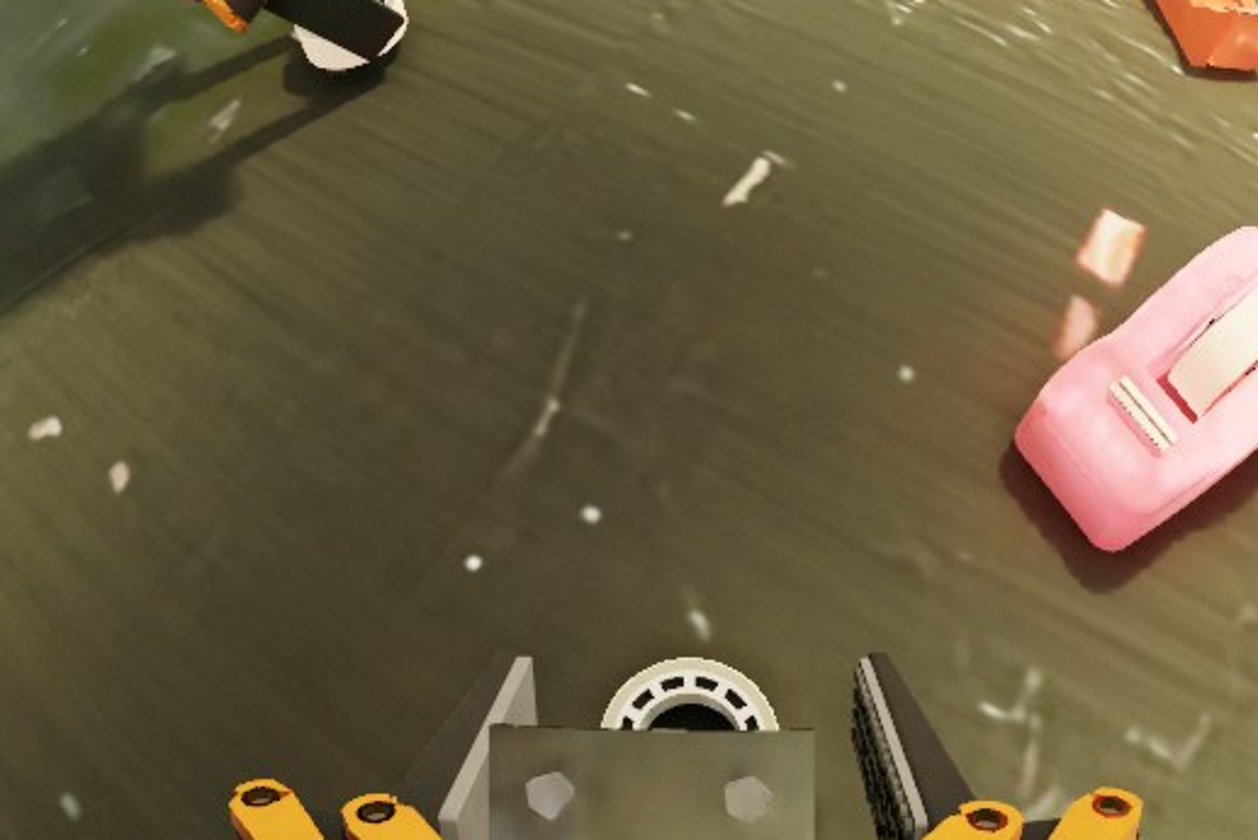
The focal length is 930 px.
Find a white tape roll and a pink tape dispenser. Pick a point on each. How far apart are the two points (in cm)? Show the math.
White tape roll: at (641, 695), depth ≈ 21.5 cm
Pink tape dispenser: at (1101, 432), depth ≈ 22.9 cm
Gap across the image ≈ 13.4 cm
Depth gap = 22.9 − 21.5 = 1.4 cm
Distance = √(gap across the image² + depth gap²) = √(13.4² + 1.4²) = 13.5 cm
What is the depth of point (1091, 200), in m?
0.306
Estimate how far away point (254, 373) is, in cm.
27.3
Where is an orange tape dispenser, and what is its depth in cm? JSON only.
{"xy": [1193, 20], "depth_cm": 33.5}
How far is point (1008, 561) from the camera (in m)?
0.245
